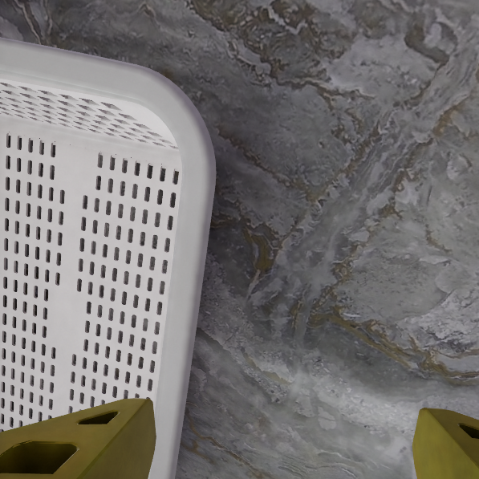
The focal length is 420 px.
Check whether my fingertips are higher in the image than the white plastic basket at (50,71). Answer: no
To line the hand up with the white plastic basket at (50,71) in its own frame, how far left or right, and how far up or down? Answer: left: 8.9 centimetres and up: 6.9 centimetres
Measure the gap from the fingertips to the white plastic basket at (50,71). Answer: 14.9 centimetres
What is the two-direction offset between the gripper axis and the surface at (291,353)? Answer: right: 0.8 centimetres and down: 10.4 centimetres
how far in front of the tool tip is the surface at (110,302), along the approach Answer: 18.5 centimetres
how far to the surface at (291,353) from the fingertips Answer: 19.0 centimetres
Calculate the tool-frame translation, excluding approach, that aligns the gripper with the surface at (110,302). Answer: left: 12.0 centimetres and down: 8.5 centimetres
